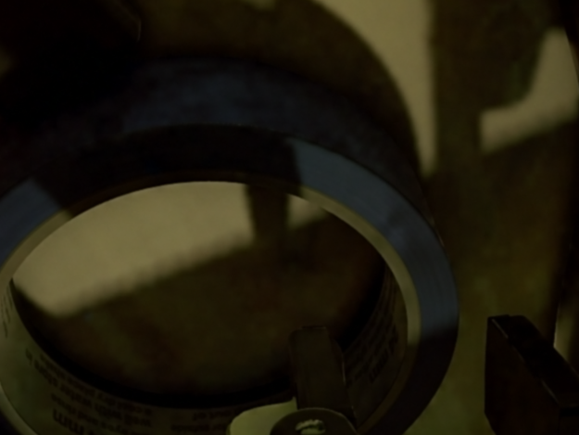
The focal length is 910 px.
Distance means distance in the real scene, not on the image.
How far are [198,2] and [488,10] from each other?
5.1 centimetres

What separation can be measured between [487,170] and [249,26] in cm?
5.6

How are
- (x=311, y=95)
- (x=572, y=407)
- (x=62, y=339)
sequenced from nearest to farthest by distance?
(x=572, y=407) < (x=311, y=95) < (x=62, y=339)

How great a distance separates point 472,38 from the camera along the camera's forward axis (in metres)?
0.164

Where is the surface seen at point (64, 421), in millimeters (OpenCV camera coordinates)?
(-45, 41, 182)

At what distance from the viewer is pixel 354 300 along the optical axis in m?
0.196

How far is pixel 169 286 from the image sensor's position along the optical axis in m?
0.189

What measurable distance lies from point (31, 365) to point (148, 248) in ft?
0.109

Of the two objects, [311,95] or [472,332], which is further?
[472,332]

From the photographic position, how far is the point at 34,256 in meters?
0.181

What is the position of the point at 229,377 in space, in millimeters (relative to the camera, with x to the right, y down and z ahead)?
(-14, 36, 206)

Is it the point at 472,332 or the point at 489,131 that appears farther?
the point at 472,332

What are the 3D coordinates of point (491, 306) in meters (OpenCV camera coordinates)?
(0.045, 0.020, 0.202)

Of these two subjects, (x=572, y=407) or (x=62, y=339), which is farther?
(x=62, y=339)

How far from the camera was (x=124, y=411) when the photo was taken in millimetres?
197

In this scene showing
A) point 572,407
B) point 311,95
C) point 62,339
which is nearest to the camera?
point 572,407

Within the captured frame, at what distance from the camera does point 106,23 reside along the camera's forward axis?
0.145 meters

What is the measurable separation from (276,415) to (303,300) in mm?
60

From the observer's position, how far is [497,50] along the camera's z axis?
166 mm

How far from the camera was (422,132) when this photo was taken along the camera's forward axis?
0.174 meters

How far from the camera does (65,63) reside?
148 mm

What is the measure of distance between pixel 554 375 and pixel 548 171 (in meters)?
0.055
